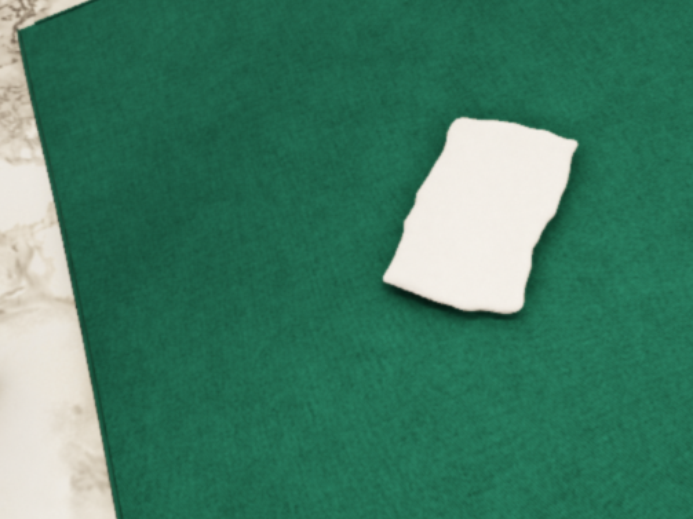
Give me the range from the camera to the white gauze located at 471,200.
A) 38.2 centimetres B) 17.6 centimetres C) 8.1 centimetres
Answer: A
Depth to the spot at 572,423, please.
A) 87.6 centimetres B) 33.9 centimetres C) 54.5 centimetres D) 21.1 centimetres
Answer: B
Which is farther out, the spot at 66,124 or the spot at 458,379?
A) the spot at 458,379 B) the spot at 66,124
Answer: B
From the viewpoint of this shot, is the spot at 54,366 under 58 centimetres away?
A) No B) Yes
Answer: B
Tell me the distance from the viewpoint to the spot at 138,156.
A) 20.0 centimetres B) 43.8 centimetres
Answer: B
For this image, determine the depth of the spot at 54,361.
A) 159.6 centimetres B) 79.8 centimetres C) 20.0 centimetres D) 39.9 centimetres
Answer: D
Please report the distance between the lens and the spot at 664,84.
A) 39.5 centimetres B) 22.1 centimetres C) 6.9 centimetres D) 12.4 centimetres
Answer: A
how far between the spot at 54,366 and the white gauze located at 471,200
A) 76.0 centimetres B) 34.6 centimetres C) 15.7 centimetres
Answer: C
